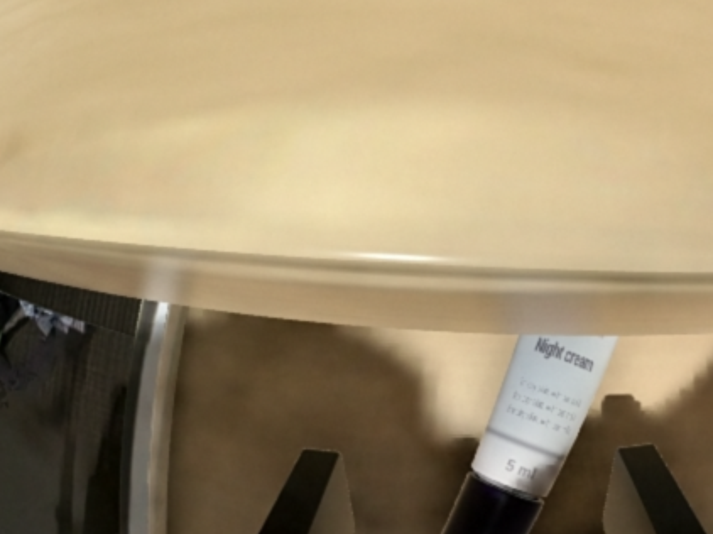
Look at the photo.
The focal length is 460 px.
Q1. How far does pixel column 24, row 362 sit from pixel column 247, row 528 (cm)? Return JSON.
A1. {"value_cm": 123.1}

Q2. Which object lies further away from the lens, pixel column 65, row 249 or pixel column 81, row 433? Return JSON.
A2. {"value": "pixel column 81, row 433"}

Q3. how far away is pixel column 345, row 139 from the camera in this shot
(Unit: cm) Return JSON.
A3. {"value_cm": 3.4}

Q4. What's nearer the camera in this picture, pixel column 247, row 528 or pixel column 24, row 362? Return JSON.
A4. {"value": "pixel column 247, row 528"}

